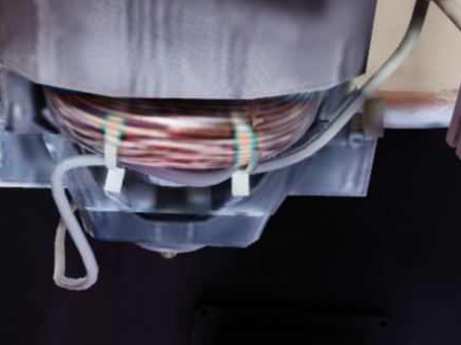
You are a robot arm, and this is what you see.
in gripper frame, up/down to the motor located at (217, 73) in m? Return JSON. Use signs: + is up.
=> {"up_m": -0.010}
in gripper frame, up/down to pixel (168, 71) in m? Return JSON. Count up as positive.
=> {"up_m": -0.010}
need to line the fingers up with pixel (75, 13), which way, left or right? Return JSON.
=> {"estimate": "left"}
